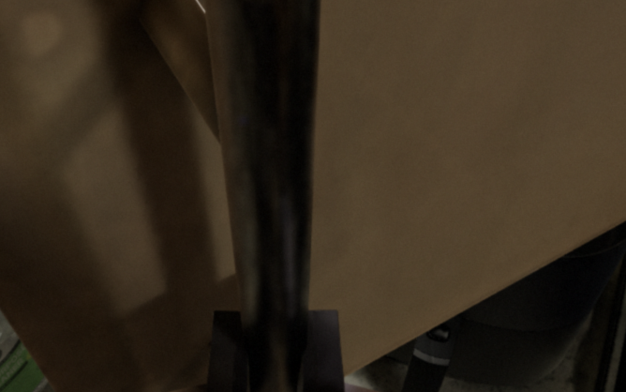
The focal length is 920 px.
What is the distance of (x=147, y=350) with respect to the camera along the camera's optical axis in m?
0.22

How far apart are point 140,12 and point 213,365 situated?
0.223 feet

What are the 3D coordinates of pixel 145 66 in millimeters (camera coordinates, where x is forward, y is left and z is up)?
(141, 26, 20)

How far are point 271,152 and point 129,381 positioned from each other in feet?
0.46

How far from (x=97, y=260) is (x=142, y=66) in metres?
0.05

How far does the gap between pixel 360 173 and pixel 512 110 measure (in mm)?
44

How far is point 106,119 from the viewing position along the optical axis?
14.6 cm

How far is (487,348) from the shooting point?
0.85 m

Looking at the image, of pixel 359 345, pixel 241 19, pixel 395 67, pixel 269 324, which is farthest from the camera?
pixel 359 345

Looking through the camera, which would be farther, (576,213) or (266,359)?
(576,213)

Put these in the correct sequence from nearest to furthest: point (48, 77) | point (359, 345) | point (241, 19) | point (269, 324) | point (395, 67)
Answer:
point (241, 19) → point (48, 77) → point (269, 324) → point (395, 67) → point (359, 345)

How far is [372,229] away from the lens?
0.785ft

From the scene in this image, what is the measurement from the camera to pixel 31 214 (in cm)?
15.5

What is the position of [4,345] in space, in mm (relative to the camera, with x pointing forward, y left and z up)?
(814, 276, -134)

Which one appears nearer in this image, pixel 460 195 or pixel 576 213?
pixel 460 195

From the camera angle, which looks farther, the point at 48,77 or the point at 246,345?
the point at 246,345

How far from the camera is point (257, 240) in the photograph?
12.7 centimetres

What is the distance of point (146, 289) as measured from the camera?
19.9 centimetres

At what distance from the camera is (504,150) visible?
0.24 m

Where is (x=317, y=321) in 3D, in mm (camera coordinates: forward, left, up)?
(183, -1, -25)

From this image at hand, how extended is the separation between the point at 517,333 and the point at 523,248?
509 millimetres

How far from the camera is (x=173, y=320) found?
0.22 m
